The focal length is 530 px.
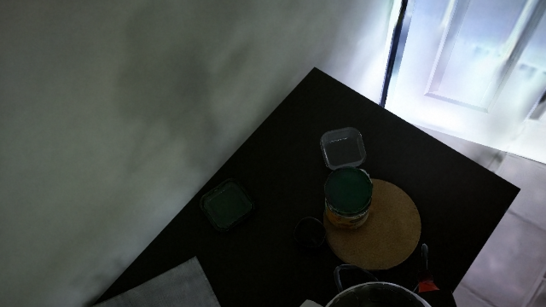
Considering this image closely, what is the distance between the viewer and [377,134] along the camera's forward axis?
3.653 feet

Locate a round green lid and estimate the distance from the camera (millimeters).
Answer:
(355, 194), 969 millimeters

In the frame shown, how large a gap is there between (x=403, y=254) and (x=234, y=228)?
32.3cm

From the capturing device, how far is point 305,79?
119.1 centimetres

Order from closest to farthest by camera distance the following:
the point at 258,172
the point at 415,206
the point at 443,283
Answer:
the point at 443,283
the point at 415,206
the point at 258,172

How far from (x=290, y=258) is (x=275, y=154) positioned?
224 millimetres

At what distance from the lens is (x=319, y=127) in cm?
113.1

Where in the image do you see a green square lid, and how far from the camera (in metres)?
[221,204], 1.056 metres

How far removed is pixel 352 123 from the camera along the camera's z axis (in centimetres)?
113.0

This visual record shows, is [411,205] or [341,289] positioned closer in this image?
[341,289]

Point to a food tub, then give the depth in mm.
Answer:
[345, 224], 986 mm

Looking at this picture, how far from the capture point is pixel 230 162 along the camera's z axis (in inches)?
43.49

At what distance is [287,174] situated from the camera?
1083mm

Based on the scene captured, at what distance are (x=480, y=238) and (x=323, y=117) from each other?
1.291ft

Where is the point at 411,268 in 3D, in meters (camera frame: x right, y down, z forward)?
(0.254, 0.210, 0.976)

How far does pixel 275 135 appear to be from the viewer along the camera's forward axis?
1.129m

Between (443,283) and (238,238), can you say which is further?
(238,238)

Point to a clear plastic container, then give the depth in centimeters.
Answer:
(341,142), 110.8 centimeters

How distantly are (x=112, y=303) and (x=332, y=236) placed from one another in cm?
42.1

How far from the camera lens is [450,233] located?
1.003 metres

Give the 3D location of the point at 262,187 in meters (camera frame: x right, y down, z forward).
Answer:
(-0.021, 0.068, 1.073)
